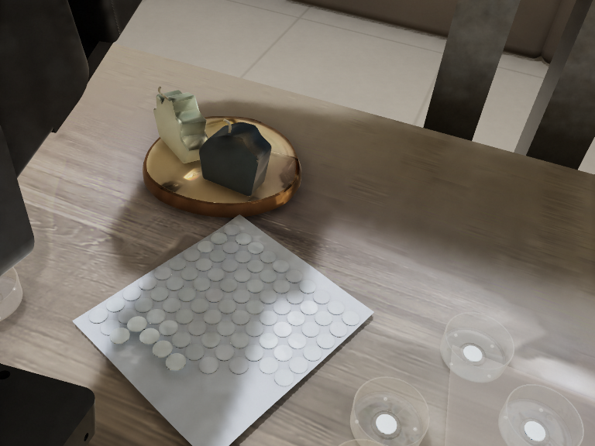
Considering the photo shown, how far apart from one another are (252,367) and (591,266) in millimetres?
235

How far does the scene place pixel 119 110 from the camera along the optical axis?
1.551 ft

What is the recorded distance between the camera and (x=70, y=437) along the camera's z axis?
16.4 cm

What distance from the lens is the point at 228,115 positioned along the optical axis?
479mm

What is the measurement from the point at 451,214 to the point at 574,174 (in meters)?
0.122

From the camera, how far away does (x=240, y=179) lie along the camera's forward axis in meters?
0.382

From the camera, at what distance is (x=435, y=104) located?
520 millimetres

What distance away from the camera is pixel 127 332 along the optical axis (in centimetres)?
31.2

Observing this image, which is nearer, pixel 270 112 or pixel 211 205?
pixel 211 205

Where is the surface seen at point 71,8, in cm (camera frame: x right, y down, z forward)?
(-7.1, -6.7, 18.4)

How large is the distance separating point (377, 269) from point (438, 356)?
69 mm

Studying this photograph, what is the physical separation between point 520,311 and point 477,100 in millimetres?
222

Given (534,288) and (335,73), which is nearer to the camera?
(534,288)

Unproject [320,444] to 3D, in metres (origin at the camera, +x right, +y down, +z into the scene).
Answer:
(0.011, 0.107, 0.281)

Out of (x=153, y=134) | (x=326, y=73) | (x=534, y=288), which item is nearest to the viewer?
(x=534, y=288)

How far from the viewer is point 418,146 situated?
0.469 meters

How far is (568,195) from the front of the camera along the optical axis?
17.24 inches
